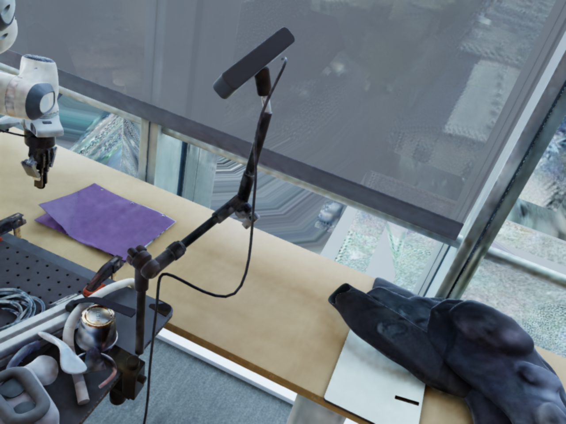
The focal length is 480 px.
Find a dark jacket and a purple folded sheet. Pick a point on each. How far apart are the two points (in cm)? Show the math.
Dark jacket: pixel (422, 342), depth ~ 111.4 cm
Purple folded sheet: pixel (112, 217), depth ~ 135.1 cm
Offset across the image ~ 85.3 cm
Depth offset = 135.1 - 111.4 = 23.7 cm
Straight-line distance = sqrt(offset across the image**2 + depth offset**2) = sqrt(85.3**2 + 23.7**2) = 88.5 cm
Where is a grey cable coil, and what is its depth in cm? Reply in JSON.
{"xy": [21, 313], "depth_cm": 86.7}
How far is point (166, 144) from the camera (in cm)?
157.7
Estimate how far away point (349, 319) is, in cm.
115.3
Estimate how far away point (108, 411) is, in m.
1.659
